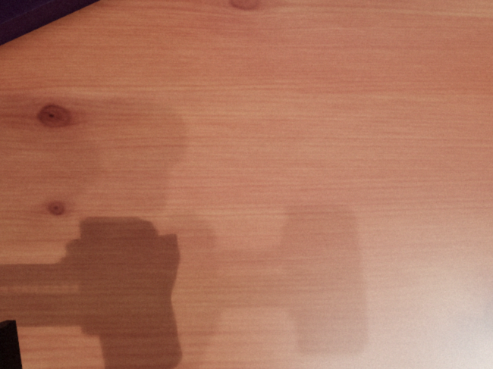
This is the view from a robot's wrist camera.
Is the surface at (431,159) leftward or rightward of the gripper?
right
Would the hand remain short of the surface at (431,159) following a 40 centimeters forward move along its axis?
no
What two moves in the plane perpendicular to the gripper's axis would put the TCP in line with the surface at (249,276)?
2.9 centimeters left, 6.3 centimeters down
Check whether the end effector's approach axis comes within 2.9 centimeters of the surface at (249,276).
no
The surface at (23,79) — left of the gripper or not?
yes
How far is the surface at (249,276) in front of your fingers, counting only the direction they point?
17.6 centimeters
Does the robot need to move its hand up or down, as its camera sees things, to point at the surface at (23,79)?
up
